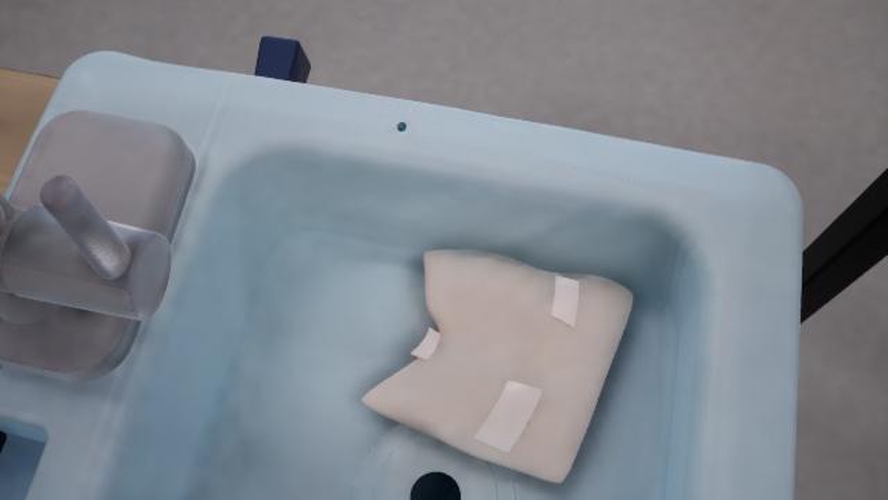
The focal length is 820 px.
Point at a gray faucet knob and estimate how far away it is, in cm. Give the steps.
Position in the image: (49, 245)
Opposite edges: (17, 219), (157, 308)
Span in pixels = √((157 − 17)² + (308 − 219)²) = 166 px
Actual span ≈ 4.3 cm
Depth = focal length × actual span / span in pixels = 820 × 4.3 / 166 = 21.2 cm
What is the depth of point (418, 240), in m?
0.319
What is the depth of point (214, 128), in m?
0.290
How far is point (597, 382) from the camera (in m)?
0.297
